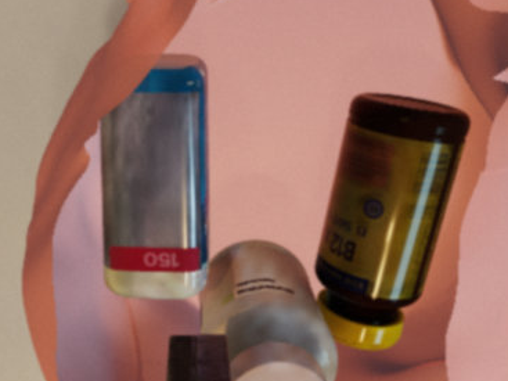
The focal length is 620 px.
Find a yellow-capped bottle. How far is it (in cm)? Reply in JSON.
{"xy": [371, 236], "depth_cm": 25.4}
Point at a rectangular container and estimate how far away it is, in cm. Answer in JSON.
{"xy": [164, 157], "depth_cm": 23.1}
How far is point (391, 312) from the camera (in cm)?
27.5
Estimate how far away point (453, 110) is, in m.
0.256
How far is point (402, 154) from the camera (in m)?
0.241
